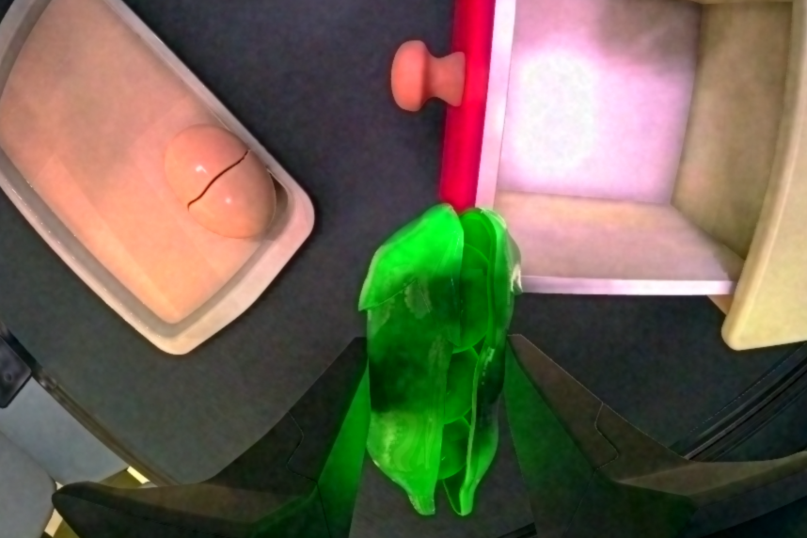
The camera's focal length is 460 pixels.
- Give me the width of the brown egg seen at (229,209), please. Give it in centimeters.
- 3.6 cm.
